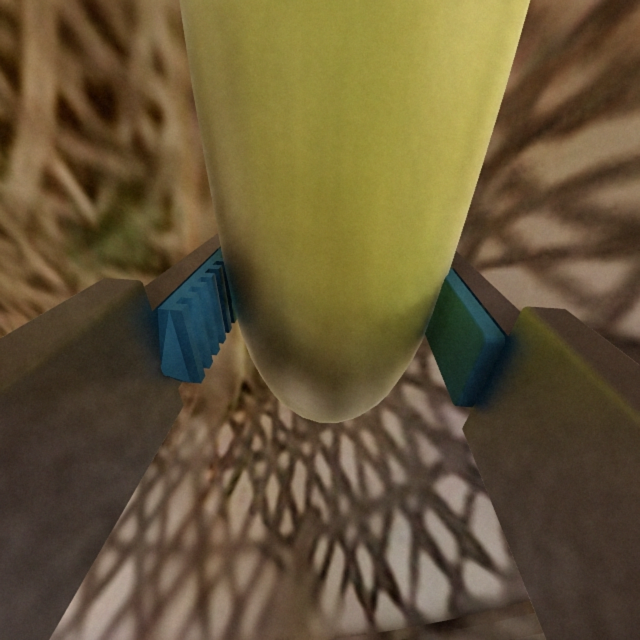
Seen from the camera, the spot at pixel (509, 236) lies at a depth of 0.116 metres.
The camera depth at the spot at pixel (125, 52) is 0.100 metres.
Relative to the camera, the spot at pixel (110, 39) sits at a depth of 0.098 metres.
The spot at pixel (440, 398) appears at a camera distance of 0.142 metres.
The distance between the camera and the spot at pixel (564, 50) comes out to 0.088 metres.
